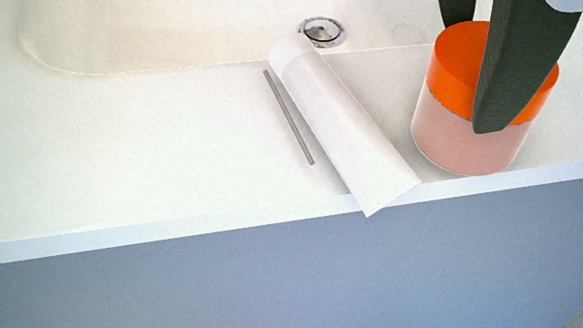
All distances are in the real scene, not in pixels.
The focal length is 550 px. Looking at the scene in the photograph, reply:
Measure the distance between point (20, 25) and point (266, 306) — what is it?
0.802 feet

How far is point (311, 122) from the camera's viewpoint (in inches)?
11.42

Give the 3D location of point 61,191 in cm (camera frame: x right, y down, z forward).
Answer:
(-11.2, 1.4, 26.9)

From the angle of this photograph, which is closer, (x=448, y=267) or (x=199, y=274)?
(x=199, y=274)

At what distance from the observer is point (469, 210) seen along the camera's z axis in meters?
0.330

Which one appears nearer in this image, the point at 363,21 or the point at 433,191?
the point at 433,191

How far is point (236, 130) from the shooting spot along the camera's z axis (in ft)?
0.986

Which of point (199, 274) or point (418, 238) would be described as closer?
point (199, 274)

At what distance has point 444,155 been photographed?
0.919 ft

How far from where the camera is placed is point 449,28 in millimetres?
275

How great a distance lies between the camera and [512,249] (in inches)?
14.86

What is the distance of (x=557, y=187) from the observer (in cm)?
33.3

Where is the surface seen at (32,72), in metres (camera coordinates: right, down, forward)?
(-0.151, -0.054, 0.323)

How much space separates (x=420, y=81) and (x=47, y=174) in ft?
0.709

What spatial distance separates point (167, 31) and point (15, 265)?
35.1 cm

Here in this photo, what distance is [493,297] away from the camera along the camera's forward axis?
42.8 cm

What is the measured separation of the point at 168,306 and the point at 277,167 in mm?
119
